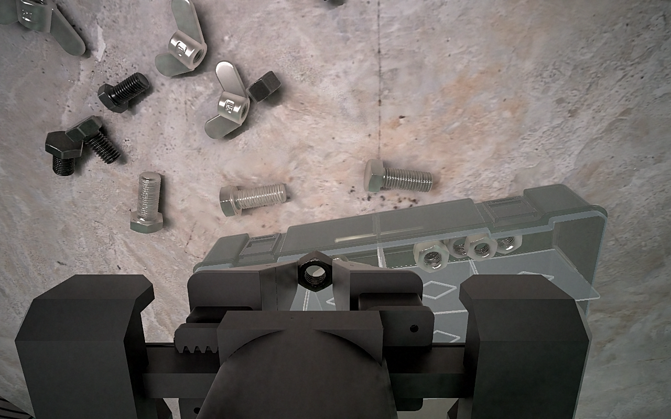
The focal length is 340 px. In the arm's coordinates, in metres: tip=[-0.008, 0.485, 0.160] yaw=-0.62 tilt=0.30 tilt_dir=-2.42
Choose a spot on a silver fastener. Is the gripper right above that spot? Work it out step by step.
Silver fastener: pixel (226, 120)
Spot straight below the gripper: (330, 197)
Gap right in the image ≈ -0.071 m
Gap up in the image ≈ 0.067 m
Image right, in the arm's axes = (cos(yaw), sin(yaw)) = (cos(-0.62), sin(-0.62)) = (0.814, -0.581)
Image up, in the arm's axes = (-sin(yaw), cos(yaw)) = (0.581, 0.814)
Move = gap right × image right + gap up × image up = -0.071 × (0.814, -0.581) + 0.067 × (0.581, 0.814) = (-0.019, 0.096) m
New position = tip + move = (-0.008, 0.485) + (-0.019, 0.096) = (-0.027, 0.581) m
Distance to move = √((-0.019)² + 0.096²) = 0.098 m
Lined up (within 0.02 m)? 0.098 ≥ 0.02, so no
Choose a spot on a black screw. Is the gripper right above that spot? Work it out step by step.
Black screw: pixel (95, 142)
Spot straight below the gripper: (330, 197)
Gap right in the image ≈ -0.174 m
Gap up in the image ≈ 0.049 m
Image right, in the arm's axes = (cos(yaw), sin(yaw)) = (cos(-0.62), sin(-0.62)) = (0.814, -0.581)
Image up, in the arm's axes = (-sin(yaw), cos(yaw)) = (0.581, 0.814)
Move = gap right × image right + gap up × image up = -0.174 × (0.814, -0.581) + 0.049 × (0.581, 0.814) = (-0.113, 0.141) m
New position = tip + move = (-0.008, 0.485) + (-0.113, 0.141) = (-0.121, 0.626) m
Distance to move = √((-0.113)² + 0.141²) = 0.181 m
Lined up (within 0.02 m)? 0.181 ≥ 0.02, so no
